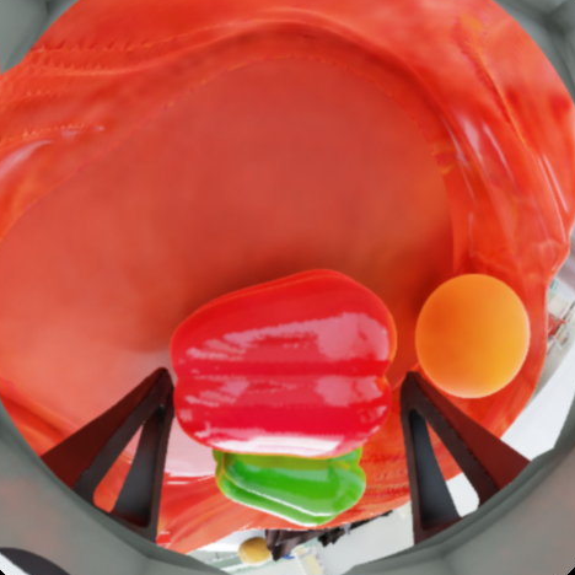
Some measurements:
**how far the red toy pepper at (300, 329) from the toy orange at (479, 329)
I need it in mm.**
98 mm.

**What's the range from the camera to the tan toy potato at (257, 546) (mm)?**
356 mm.

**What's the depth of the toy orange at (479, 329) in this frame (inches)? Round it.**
4 in.

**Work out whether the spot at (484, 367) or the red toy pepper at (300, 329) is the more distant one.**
The spot at (484, 367).

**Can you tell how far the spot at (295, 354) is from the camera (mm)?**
72 mm.

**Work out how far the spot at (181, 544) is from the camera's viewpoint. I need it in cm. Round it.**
15 cm.

